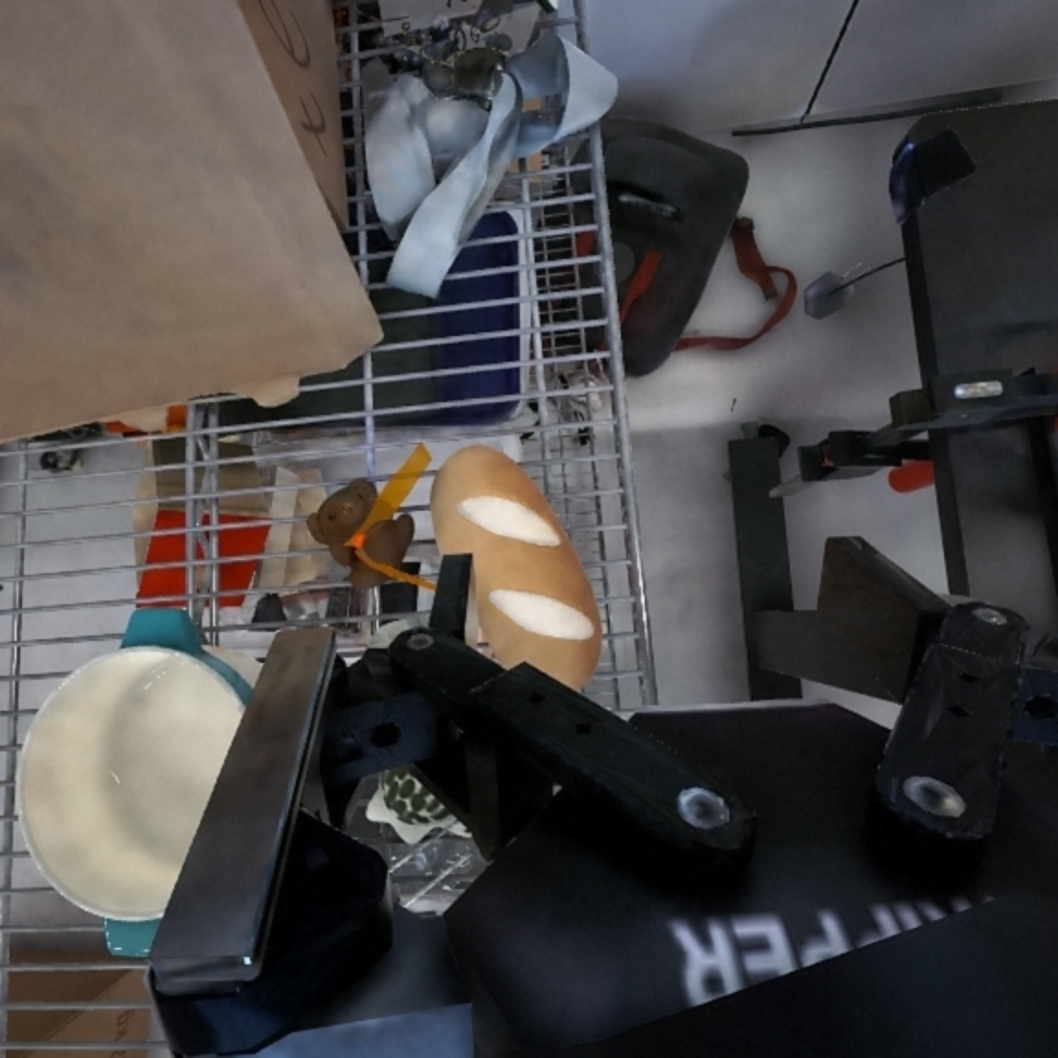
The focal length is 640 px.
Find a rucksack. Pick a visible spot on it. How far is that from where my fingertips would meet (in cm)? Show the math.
Where the fingertips would meet: pixel (637, 559), depth ≈ 17.1 cm
Rucksack: pixel (673, 186), depth ≈ 97.9 cm
Ahead = object depth - fingertip depth = 97.9 - 17.1 = 80.8 cm
Right of the fingertips ≈ 21.6 cm
Down from the fingertips ≈ -53.4 cm
Straight-line distance = sqrt(ahead^2 + right^2 + down^2) = sqrt(80.8^2 + 21.6^2 + (-53.4)^2) = 99.2 cm
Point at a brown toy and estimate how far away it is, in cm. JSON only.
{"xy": [373, 557], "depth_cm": 34.5}
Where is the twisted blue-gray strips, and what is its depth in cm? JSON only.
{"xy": [458, 202], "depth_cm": 37.5}
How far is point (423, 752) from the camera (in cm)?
11.5
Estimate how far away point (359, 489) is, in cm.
35.5
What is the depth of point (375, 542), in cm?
34.7
